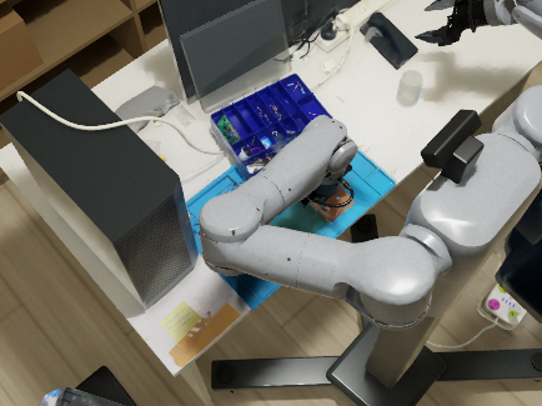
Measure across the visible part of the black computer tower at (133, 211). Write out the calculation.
Actual size ~ 46.2 cm
Edges: (40, 108), (189, 273)
Apparent size = sqrt((189 - 40)**2 + (273 - 108)**2) = 222 px
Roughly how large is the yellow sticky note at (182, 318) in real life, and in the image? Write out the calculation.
Actual size ~ 7.4 cm
Edges: (168, 333), (192, 308)
Apparent size = sqrt((192 - 168)**2 + (333 - 308)**2) = 35 px
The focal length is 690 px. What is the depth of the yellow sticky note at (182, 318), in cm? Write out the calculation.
Depth = focal length * actual size / apparent size = 690 * 7.4 / 35 = 145.9 cm
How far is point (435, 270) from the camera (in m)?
1.026
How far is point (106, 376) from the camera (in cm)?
174.5
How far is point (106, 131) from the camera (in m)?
1.292
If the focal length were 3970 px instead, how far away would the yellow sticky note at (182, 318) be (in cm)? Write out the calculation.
Depth = focal length * actual size / apparent size = 3970 * 7.4 / 35 = 839.4 cm
